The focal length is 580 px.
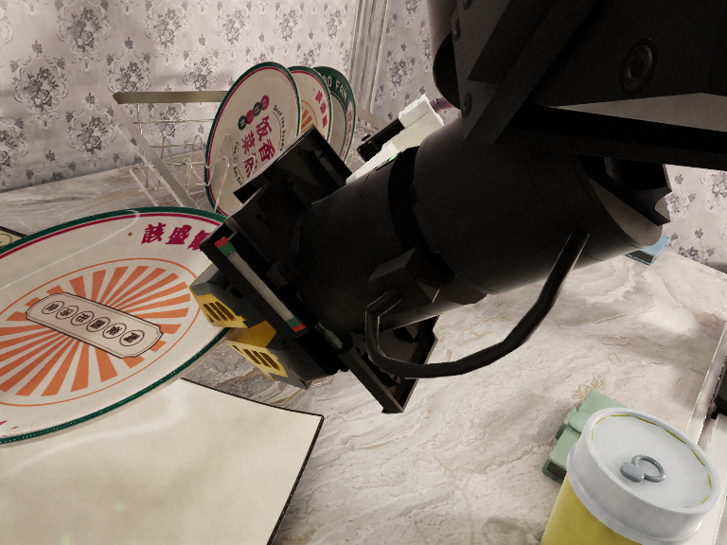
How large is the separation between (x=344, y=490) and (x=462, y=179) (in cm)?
29.5

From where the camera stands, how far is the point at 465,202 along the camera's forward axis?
0.515 feet

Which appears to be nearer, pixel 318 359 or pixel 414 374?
pixel 414 374

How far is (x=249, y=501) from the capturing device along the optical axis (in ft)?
1.164

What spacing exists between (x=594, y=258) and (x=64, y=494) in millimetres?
337

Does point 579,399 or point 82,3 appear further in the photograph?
point 82,3

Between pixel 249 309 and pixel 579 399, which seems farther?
pixel 579 399

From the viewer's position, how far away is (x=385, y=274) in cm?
17.2

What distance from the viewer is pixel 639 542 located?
30.5 cm

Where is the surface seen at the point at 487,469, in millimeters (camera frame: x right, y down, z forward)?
(91, 146, 429)

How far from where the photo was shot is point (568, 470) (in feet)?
1.105

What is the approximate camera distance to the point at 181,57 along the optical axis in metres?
0.808

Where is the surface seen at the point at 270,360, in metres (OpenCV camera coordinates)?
(-0.041, 0.038, 0.254)

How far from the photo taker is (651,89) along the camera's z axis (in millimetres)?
79

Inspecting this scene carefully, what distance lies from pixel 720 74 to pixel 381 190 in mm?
117

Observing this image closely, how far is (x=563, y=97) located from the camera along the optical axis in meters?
0.101

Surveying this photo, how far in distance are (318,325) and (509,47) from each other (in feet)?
0.446

